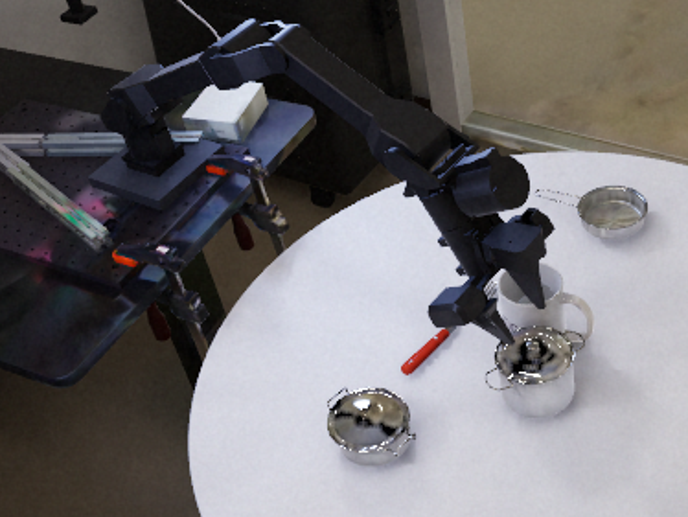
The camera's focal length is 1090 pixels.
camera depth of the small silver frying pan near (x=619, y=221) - 1.54 metres.
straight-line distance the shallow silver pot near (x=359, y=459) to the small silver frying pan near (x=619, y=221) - 0.54 metres.
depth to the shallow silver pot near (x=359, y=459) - 1.28 metres.
